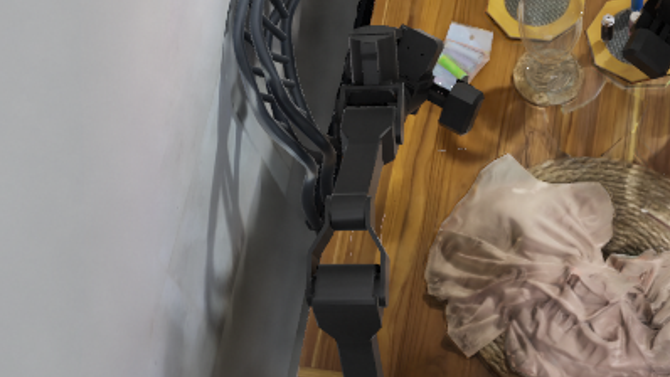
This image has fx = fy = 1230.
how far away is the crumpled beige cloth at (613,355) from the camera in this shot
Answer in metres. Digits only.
1.51
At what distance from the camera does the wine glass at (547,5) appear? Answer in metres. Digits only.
1.67
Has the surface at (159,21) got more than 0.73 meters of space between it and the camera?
Yes
